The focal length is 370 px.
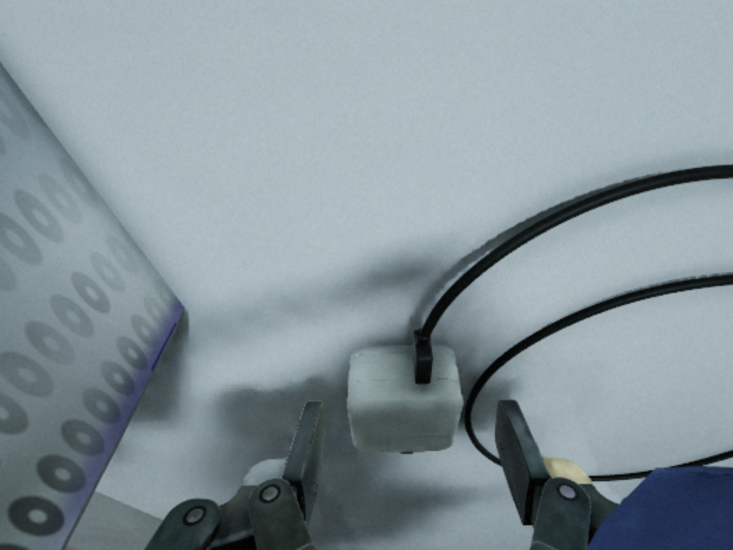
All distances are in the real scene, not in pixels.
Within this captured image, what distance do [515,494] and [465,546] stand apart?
314mm

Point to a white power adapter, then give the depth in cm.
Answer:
(411,407), 13.7 cm

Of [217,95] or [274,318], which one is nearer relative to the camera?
[217,95]

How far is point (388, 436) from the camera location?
0.500ft

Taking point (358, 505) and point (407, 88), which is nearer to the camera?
point (407, 88)

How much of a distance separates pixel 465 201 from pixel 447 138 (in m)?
0.021

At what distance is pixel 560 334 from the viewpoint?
0.151 m

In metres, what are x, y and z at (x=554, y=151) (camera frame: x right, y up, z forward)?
(0.052, 0.034, 0.099)

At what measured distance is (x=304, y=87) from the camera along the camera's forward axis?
0.299 feet

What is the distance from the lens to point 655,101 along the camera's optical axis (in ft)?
0.292

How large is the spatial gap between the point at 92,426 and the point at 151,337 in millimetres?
31

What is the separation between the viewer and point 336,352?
0.531 ft

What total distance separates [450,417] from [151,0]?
148 millimetres

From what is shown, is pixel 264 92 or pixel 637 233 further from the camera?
pixel 637 233

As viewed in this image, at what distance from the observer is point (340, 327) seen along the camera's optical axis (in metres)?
0.151

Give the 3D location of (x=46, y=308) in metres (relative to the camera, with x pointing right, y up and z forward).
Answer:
(-0.075, -0.008, 0.093)

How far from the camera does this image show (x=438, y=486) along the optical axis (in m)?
0.263

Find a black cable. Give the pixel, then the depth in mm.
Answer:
(642, 187), 97 mm

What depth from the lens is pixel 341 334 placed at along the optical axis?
154 mm
